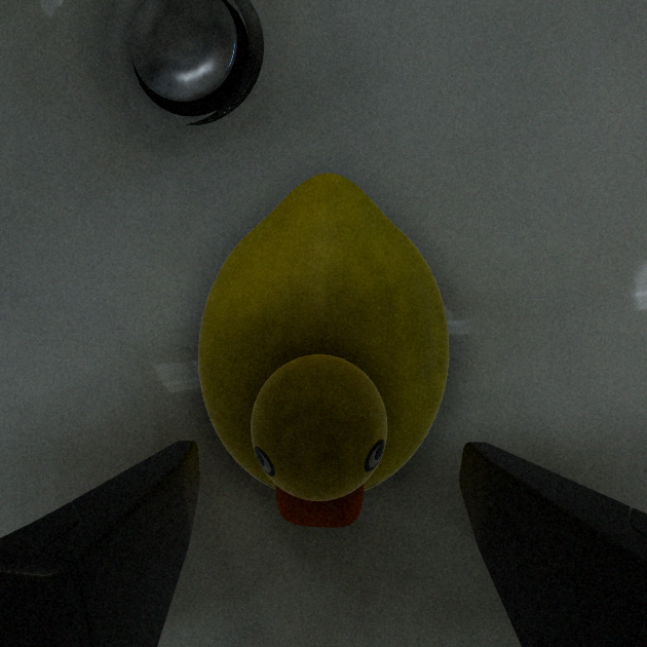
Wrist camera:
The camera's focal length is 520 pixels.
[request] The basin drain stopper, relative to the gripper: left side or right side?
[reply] Left
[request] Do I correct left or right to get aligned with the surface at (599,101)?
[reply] Right
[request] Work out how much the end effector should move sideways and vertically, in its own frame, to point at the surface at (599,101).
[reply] Right 8.3 centimeters / up 7.8 centimeters
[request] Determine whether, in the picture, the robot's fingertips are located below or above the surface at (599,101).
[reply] Below
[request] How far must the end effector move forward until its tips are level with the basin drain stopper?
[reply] 9.6 centimeters
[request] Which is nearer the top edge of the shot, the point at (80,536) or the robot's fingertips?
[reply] The robot's fingertips
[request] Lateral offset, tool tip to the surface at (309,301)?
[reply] Left 0.4 centimeters
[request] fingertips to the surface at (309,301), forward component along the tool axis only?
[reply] 3.9 centimeters
